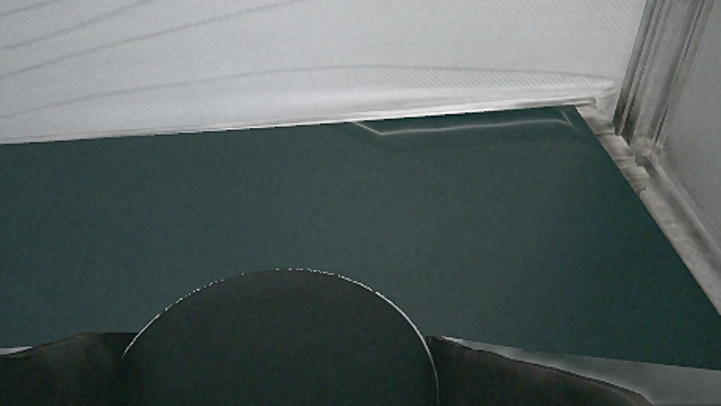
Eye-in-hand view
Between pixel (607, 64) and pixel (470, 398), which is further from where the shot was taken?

Pixel (607, 64)

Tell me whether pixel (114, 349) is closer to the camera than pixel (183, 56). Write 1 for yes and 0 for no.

1

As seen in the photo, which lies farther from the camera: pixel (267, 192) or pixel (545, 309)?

Pixel (267, 192)

